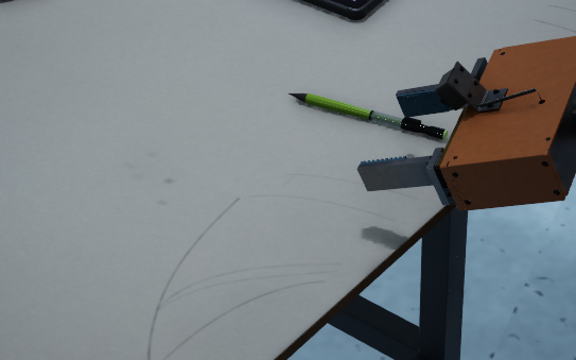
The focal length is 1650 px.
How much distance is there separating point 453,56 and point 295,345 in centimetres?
38.9

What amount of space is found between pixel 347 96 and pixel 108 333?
34.9 cm

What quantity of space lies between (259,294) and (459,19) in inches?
16.27

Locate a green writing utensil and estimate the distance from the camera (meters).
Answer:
(318,102), 1.457 meters

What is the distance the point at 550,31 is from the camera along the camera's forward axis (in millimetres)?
1543

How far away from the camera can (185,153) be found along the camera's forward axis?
141.8 centimetres

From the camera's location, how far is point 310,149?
4.651 ft

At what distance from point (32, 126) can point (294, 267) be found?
0.976 feet

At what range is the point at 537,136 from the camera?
1.223m

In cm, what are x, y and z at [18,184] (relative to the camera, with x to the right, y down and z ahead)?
(-22.7, 0.4, 139.3)

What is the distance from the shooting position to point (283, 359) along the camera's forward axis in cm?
123.8

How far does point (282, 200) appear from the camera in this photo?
4.484 ft

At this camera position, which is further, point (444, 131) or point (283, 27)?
point (283, 27)

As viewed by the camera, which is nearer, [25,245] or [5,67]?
[25,245]

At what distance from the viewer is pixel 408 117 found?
142.9 centimetres

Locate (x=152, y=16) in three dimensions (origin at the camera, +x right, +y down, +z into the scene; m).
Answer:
(-0.130, -0.156, 1.582)

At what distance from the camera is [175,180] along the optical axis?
1.391 metres

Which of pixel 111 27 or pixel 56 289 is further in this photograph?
pixel 111 27
